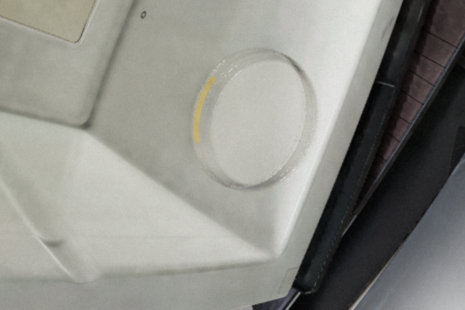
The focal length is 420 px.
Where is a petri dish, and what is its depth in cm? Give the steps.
Location: (237, 136)
Edge pixels: (231, 187), (276, 51)
Span in the image = sqrt((276 - 231)^2 + (187 - 51)^2) = 143 px
Actual span: about 9.0 cm
Distance from the camera = focal length * actual span / span in the image = 420 * 9.0 / 143 = 26.4 cm
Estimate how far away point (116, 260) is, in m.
0.166
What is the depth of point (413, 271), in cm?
29.2
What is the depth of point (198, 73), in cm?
32.4
